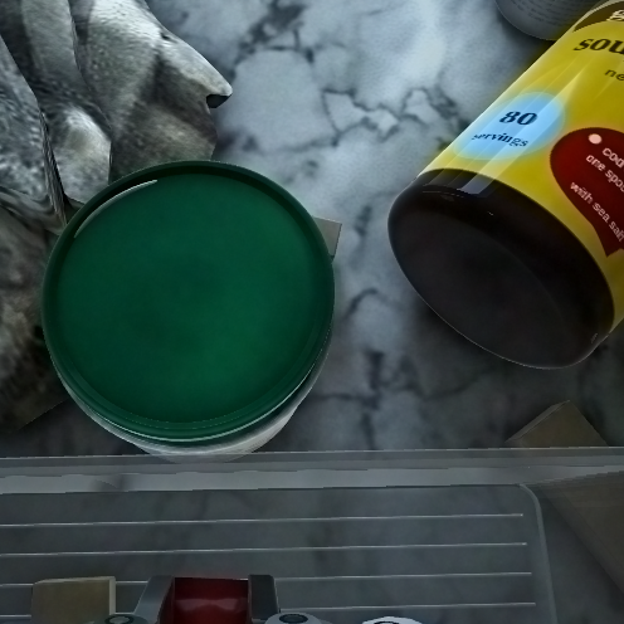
the green lid at (175, 282) from gripper fingertips (cm) = 9.1
